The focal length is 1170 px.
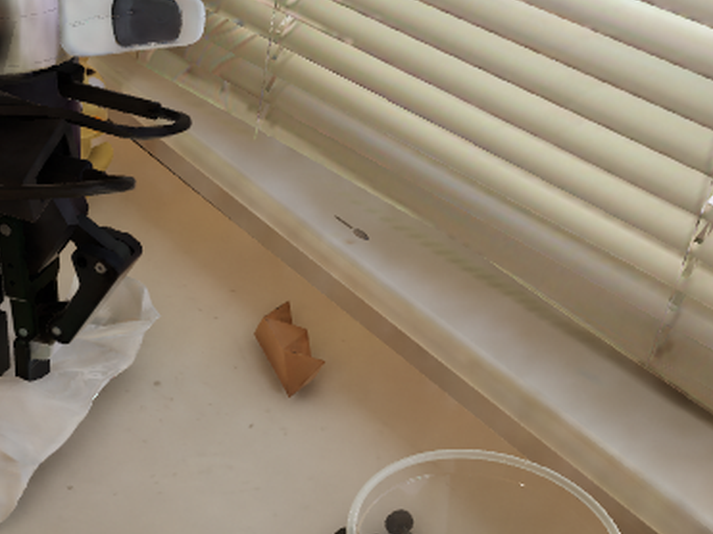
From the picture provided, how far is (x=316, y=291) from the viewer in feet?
2.42

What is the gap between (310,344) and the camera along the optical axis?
0.68 meters

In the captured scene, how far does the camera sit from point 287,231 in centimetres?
67.4

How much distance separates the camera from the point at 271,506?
556 millimetres

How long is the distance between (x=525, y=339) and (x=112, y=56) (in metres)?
0.41

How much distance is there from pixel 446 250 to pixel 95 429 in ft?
0.69

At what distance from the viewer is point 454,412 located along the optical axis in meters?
0.64

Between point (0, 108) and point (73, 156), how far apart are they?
0.03 metres

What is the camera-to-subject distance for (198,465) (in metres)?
0.58

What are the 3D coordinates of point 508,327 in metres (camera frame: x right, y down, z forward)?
(0.074, 0.031, 0.582)

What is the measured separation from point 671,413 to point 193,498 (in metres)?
0.23

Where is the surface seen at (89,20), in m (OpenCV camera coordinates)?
(-0.108, -0.099, 0.481)

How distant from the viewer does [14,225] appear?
1.718 ft

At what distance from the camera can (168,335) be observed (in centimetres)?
67.5

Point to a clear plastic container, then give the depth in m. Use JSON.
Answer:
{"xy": [489, 519], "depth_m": 0.440}
